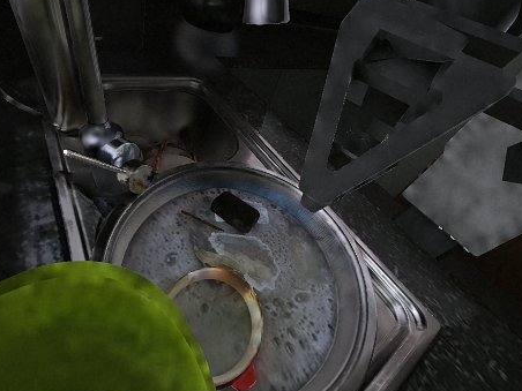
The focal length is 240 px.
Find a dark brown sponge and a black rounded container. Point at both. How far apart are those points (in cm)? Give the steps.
Dark brown sponge: at (226, 203), depth ≈ 40.5 cm
Black rounded container: at (215, 14), depth ≈ 89.5 cm
Offset across the image ≈ 66.7 cm
Depth offset = 89.5 - 40.5 = 49.0 cm
Total distance = √(offset across the image² + depth offset²) = √(66.7² + 49.0²) = 82.8 cm
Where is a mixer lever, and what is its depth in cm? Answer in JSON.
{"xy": [135, 178], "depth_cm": 29.2}
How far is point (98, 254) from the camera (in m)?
0.266
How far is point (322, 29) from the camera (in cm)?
162.8
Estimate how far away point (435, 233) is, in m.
0.502
